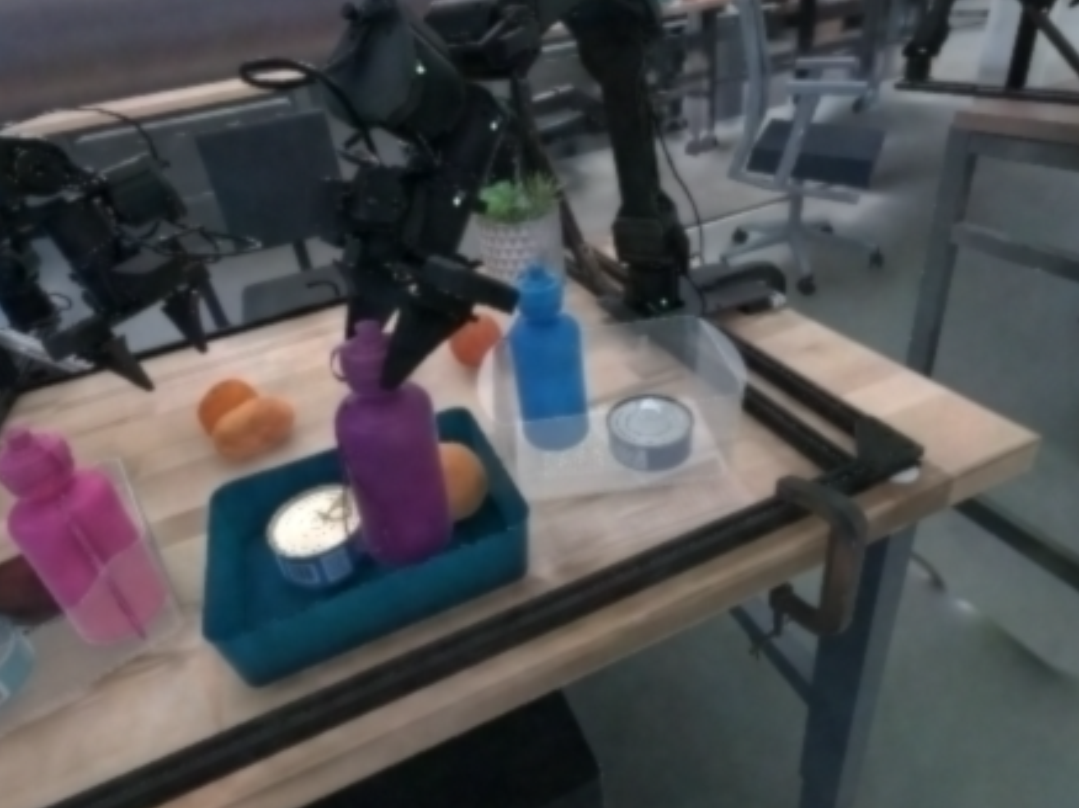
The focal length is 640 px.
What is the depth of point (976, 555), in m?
1.449
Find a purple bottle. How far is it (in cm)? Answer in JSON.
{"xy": [383, 456], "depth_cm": 45.0}
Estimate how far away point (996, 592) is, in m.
1.365
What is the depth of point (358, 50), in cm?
35.6
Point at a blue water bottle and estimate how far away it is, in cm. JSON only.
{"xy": [557, 353], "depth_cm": 60.6}
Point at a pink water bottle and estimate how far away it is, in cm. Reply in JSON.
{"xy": [67, 553], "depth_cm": 48.2}
